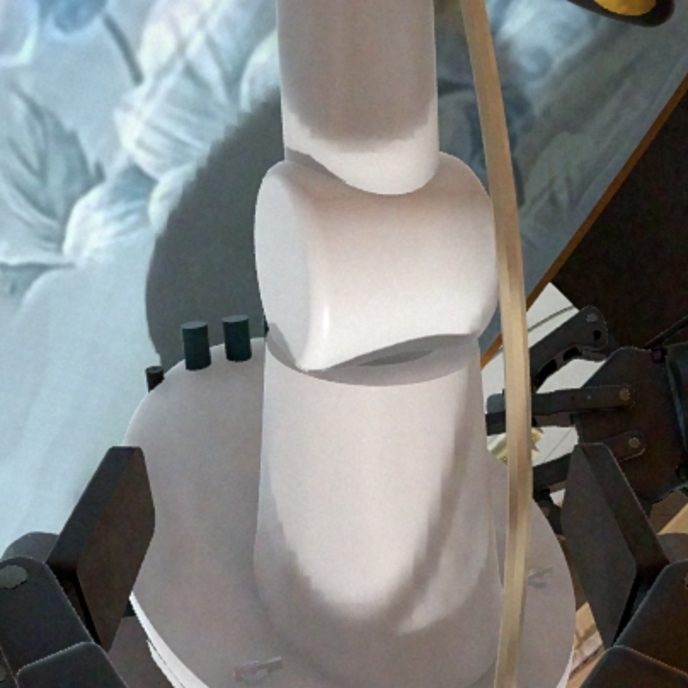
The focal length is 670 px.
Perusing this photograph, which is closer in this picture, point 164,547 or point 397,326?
point 397,326

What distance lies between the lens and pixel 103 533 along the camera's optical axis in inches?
4.22

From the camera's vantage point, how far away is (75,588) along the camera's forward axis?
97 mm

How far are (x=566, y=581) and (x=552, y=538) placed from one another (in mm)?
22

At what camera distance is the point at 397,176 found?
0.14m

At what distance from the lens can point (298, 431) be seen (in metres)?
0.15

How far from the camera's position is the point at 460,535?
153 mm

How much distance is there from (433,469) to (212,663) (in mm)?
83

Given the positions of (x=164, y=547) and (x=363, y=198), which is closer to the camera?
(x=363, y=198)

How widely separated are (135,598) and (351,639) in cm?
7.5

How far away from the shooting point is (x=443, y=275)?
5.51 inches

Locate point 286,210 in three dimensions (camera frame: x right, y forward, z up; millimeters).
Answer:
(-12, 139, 28)

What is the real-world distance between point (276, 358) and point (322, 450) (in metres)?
0.02

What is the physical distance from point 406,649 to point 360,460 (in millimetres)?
52

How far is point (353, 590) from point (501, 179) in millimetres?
99

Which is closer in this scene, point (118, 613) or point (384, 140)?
point (118, 613)

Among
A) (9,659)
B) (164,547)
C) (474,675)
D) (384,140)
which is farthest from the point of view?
(164,547)

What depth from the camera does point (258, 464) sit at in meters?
0.23

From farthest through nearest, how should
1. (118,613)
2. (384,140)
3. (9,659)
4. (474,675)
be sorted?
1. (474,675)
2. (384,140)
3. (118,613)
4. (9,659)

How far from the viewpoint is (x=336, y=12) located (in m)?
0.12

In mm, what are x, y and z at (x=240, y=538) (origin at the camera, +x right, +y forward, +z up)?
(-33, 204, -61)

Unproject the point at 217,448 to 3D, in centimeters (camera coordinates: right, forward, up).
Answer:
(-4.5, 23.4, -3.7)

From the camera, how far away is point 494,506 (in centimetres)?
22.2
